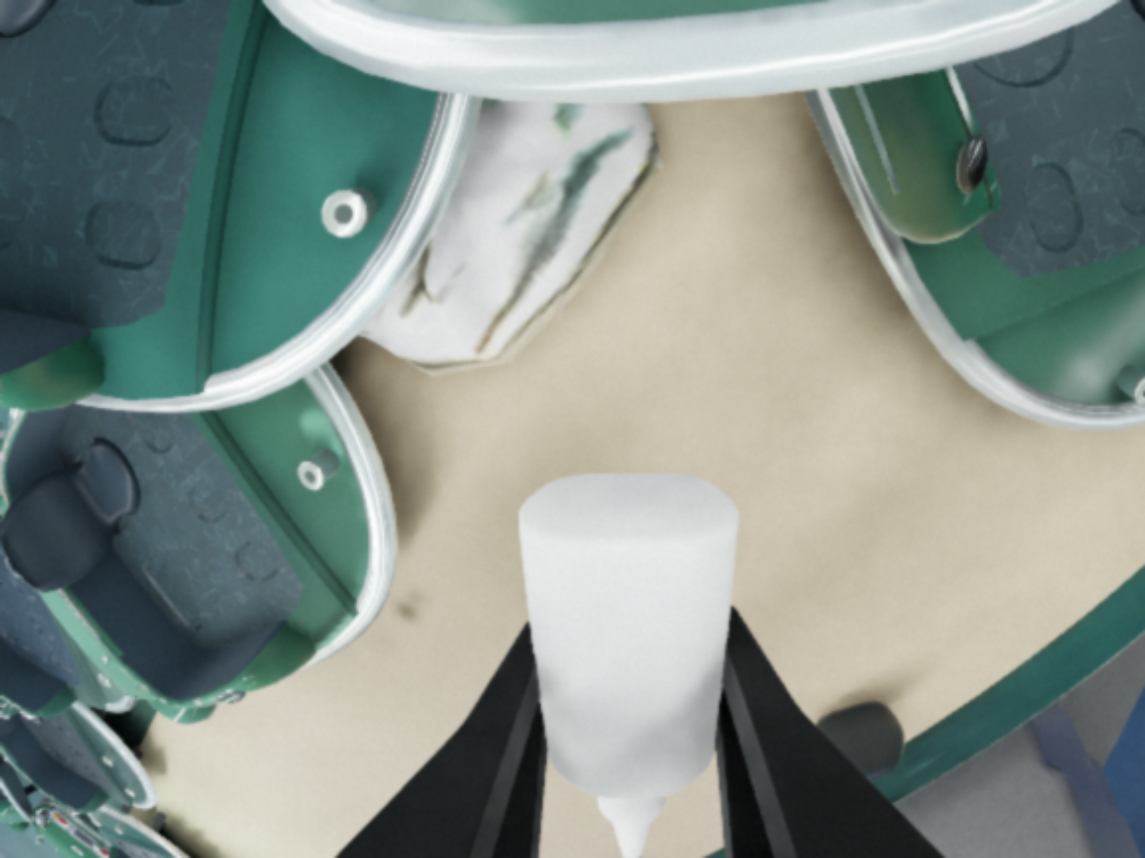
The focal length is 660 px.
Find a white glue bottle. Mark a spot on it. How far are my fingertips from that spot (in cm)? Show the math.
Where the fingertips would meet: at (630, 632), depth ≈ 12.5 cm
White glue bottle: at (619, 724), depth ≈ 10.7 cm
Forward = object depth - fingertip depth = 10.7 - 12.5 = -1.8 cm
Right of the fingertips ≈ -0.2 cm
Down from the fingertips ≈ 1.2 cm
Total distance = √(forward² + right² + down²) = √((-1.8)² + (-0.2)² + 1.2²) = 2.2 cm
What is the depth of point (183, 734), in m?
0.323
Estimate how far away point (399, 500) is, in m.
0.213
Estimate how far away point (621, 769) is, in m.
0.113
